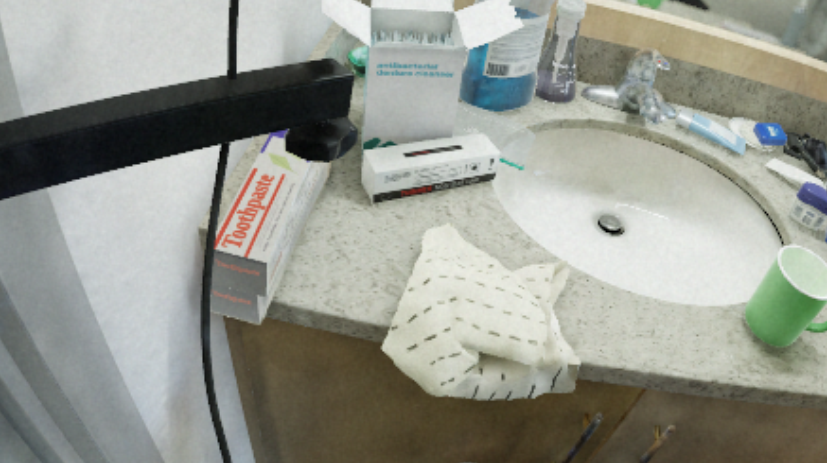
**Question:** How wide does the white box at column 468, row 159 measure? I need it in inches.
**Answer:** 2.4

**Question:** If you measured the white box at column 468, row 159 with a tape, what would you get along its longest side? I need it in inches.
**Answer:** 6.3

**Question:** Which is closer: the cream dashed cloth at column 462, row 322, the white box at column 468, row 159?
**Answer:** cream dashed cloth

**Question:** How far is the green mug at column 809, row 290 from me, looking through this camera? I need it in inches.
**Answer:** 21.3

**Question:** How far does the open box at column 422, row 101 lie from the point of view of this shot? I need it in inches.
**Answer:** 26.0

